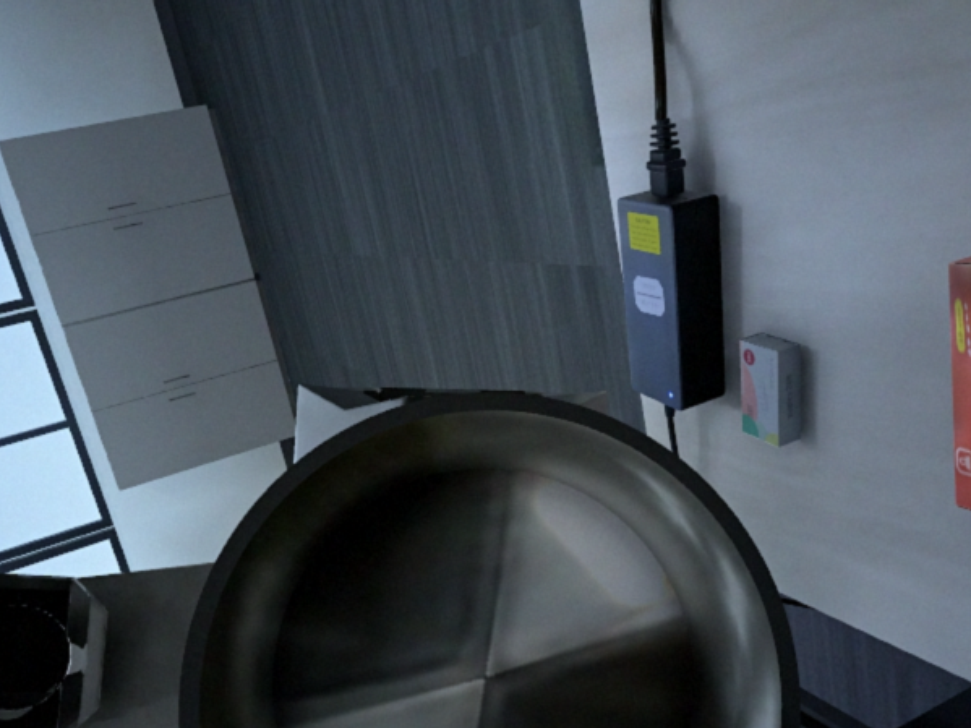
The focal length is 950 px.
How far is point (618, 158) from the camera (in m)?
0.600
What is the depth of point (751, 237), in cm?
51.3
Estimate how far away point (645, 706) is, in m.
0.133
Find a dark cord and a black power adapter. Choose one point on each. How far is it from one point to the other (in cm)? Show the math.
Dark cord: at (654, 8), depth ≈ 51.5 cm
Black power adapter: at (681, 307), depth ≈ 53.8 cm
Offset in the image plane ≈ 15.9 cm
Depth offset = 53.8 − 51.5 = 2.3 cm
Straight-line distance = √(offset in the image plane² + depth offset²) = √(15.9² + 2.3²) = 16.1 cm
